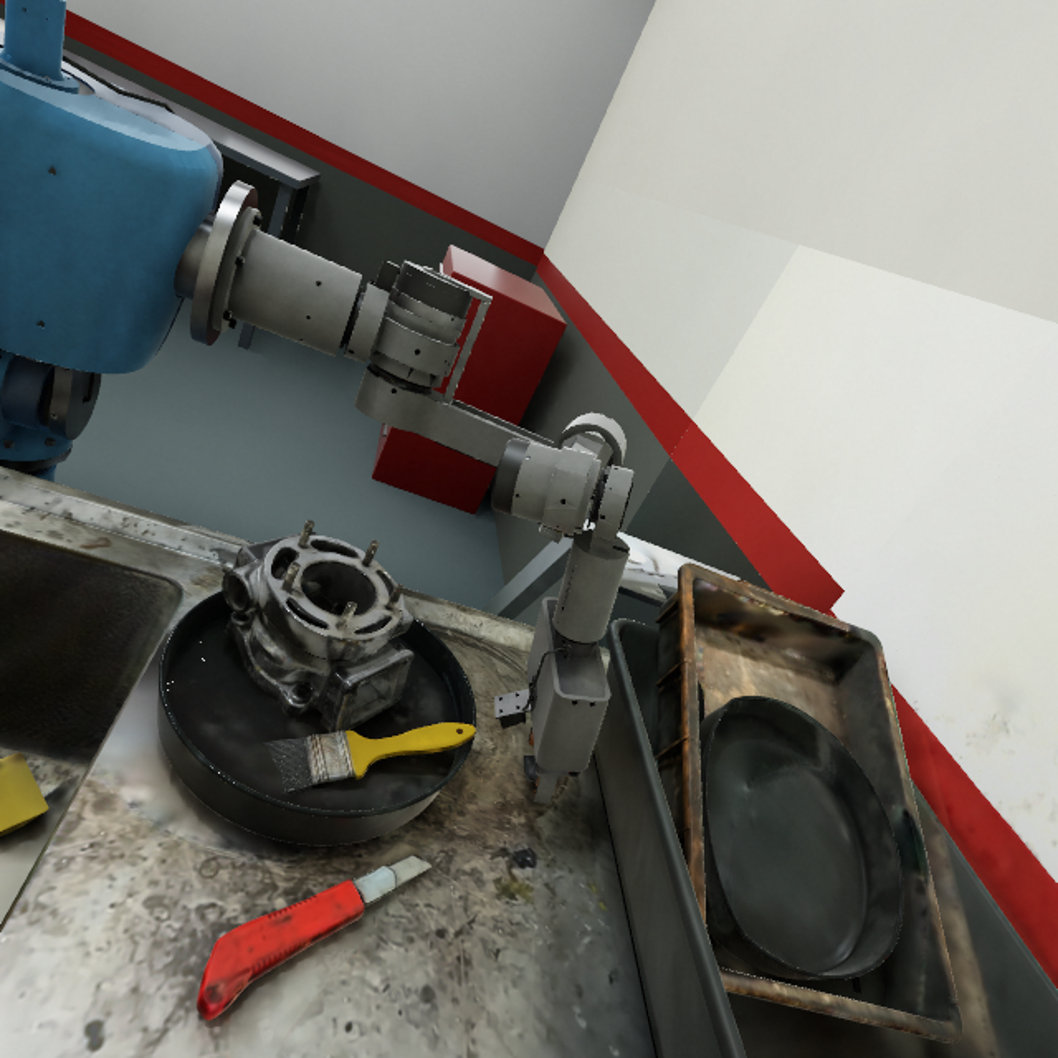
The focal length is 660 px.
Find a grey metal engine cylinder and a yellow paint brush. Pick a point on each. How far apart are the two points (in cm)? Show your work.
Grey metal engine cylinder: at (329, 650), depth ~ 54.6 cm
Yellow paint brush: at (336, 767), depth ~ 53.4 cm
Difference across the image ~ 9.3 cm
Depth difference = 54.6 - 53.4 = 1.2 cm
Distance = sqrt(difference across the image**2 + depth difference**2) = sqrt(9.3**2 + 1.2**2) = 9.4 cm
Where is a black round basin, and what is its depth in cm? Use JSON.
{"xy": [194, 688], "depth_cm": 54.8}
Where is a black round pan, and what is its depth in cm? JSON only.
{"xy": [764, 881], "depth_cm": 59.9}
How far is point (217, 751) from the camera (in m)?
0.512
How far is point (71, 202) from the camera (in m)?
0.565
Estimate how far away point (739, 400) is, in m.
1.468
